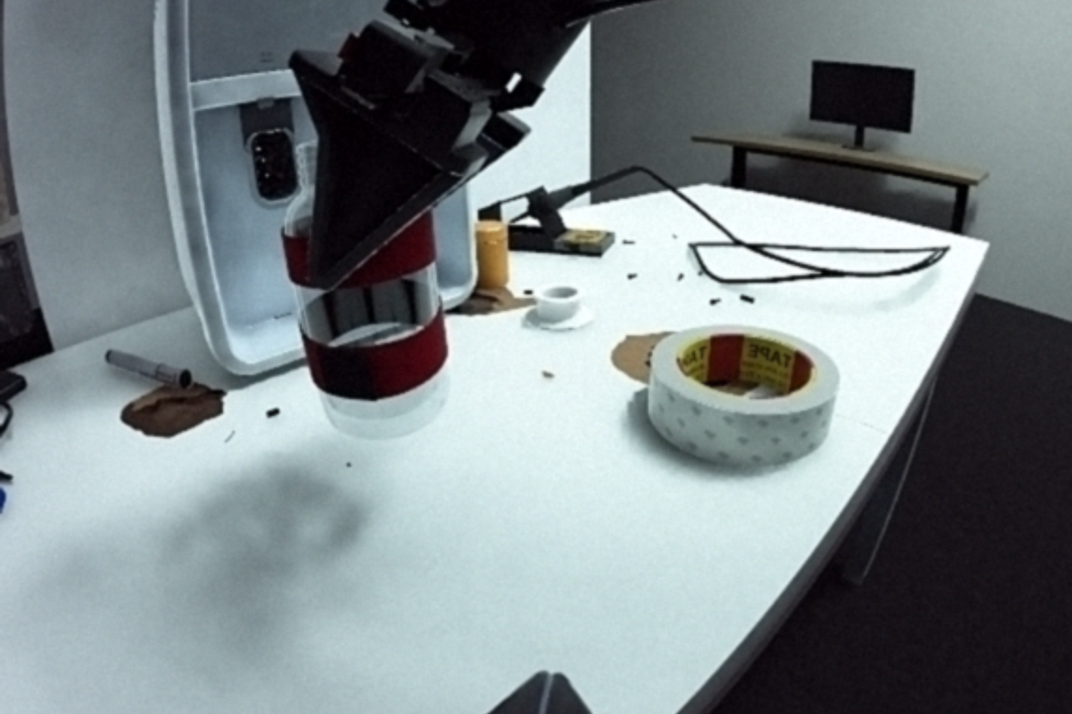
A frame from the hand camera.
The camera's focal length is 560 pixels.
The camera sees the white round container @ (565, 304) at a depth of 17.6 inches.
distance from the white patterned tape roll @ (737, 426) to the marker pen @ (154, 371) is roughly 16.6 inches
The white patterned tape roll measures 4.1 inches across.
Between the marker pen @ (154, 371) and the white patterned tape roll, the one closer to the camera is the white patterned tape roll.
